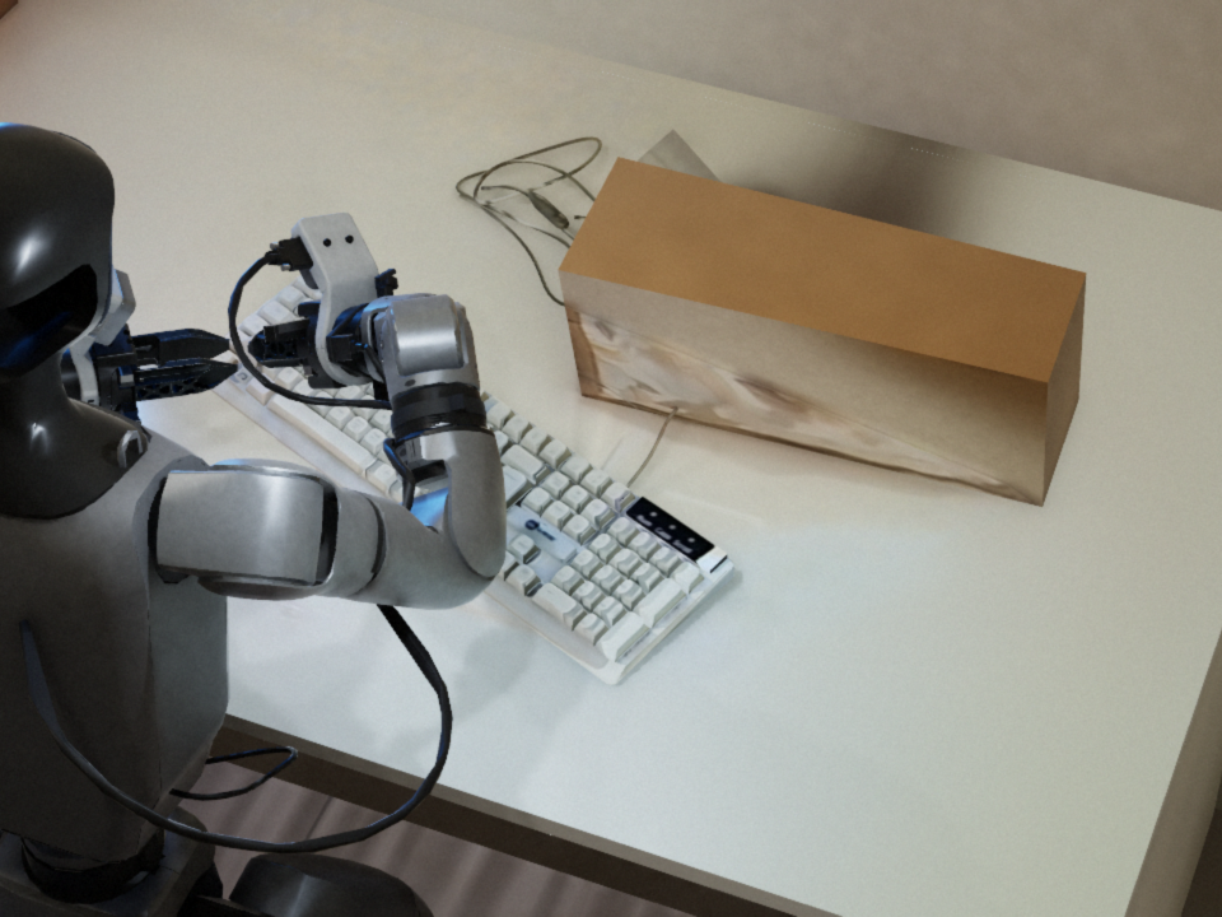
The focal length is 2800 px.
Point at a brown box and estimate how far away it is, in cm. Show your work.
Position in the image: (702, 275)
Edge pixels: (560, 266), (1079, 395)
Size in the image = √((1079 − 560)² + (395 − 266)²) = 535 px
True size ≈ 37.9 cm
Distance = focal length × true size / size in the image = 2800 × 37.9 / 535 = 198.4 cm
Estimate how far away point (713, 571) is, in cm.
196.4
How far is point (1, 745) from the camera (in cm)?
173.2
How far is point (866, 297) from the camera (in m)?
1.952
